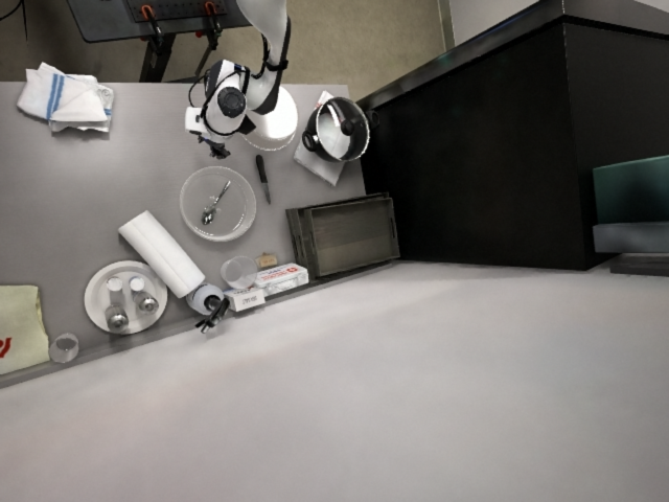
Input: distance from camera to the clear plastic cup at (244,269) in feet?
Output: 4.6
Input: Does the wooden tray at (358,224) or the spray bottle at (192,296) sit farther from the camera?
Output: wooden tray
Input: Camera-to-clear plastic bowl at (229,224) range in feet?
Output: 4.5
Input: Pick the farther one: the white paper towel roll at (175,264) or the point at (128,397).
Output: white paper towel roll at (175,264)
Input: Could you work out the distance between the white paper towel roll at (175,264) and the point at (87,19) in feet?
Output: 2.5
Input: Figure out whether the point at (283,260) or the point at (87,19) is nearer the camera.
Output: point at (87,19)
Input: Calculate the distance from the clear plastic cup at (244,269) to the clear plastic bowl at (229,224). Use feet.
Output: 0.6
